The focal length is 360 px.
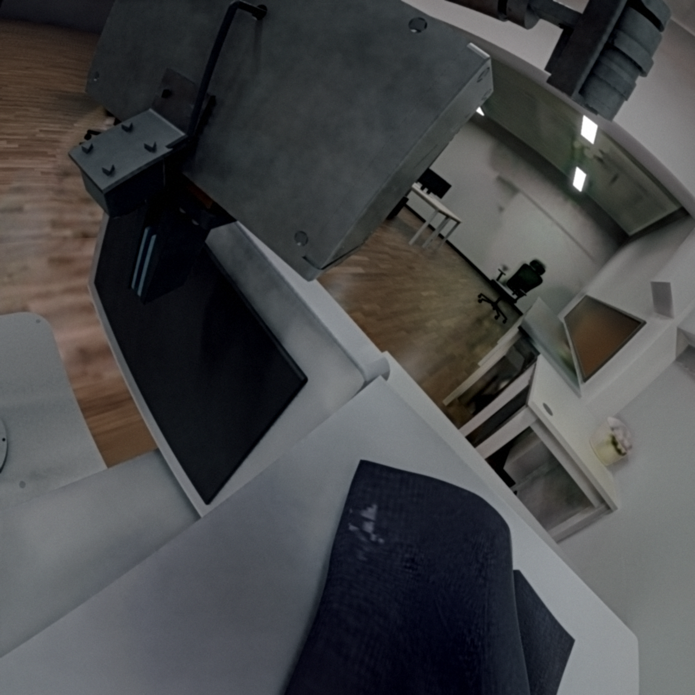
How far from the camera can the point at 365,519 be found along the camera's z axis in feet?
0.29

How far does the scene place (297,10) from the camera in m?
0.07

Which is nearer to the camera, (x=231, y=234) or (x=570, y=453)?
(x=231, y=234)

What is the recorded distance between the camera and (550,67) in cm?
22.0

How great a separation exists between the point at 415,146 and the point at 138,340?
0.30 meters

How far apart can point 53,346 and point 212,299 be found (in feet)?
2.30

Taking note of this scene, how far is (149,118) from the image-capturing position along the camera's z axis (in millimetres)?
94

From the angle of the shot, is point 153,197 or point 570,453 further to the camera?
point 570,453

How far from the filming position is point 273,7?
0.222 ft

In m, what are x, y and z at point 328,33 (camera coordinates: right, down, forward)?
(-0.005, -0.082, 0.068)

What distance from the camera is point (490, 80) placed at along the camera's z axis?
0.08 m

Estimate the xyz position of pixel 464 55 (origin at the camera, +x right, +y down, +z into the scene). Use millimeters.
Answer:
(27, -68, 61)

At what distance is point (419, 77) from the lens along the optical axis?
68 mm

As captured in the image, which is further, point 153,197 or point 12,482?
point 12,482

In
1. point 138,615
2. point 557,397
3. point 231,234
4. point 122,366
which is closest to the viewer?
point 138,615

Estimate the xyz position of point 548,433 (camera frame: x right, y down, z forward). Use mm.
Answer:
(770, 330, 1200)

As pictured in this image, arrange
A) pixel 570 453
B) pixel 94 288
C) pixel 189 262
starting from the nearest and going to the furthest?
pixel 189 262 < pixel 94 288 < pixel 570 453

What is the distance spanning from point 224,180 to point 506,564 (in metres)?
0.14

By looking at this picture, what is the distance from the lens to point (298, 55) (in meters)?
0.07

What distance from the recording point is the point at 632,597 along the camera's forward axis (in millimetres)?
601

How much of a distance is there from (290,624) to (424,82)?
13.4 centimetres

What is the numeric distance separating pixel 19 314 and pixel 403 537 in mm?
946

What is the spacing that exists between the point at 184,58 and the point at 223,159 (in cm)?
4.3
